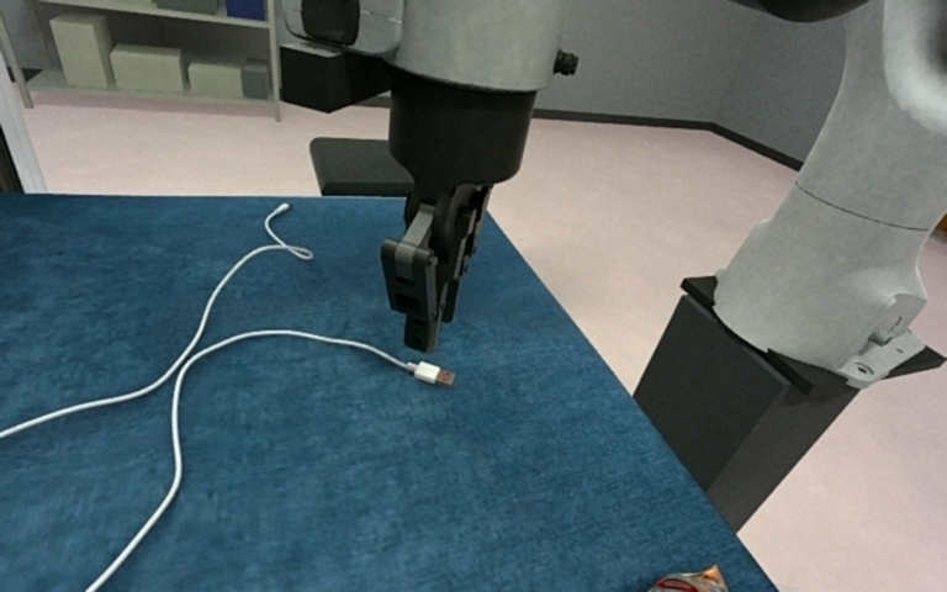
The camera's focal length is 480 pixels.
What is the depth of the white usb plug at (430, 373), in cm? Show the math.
True size ≈ 3.7 cm
Edge pixels: (407, 365), (452, 381)
Size in pixels = √((452 - 407)² + (381 - 365)²) = 48 px
Depth = focal length · true size / size in pixels = 480 · 3.7 / 48 = 37.0 cm
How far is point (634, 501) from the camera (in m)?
0.306
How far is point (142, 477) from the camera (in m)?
0.268
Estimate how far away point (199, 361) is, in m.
0.343
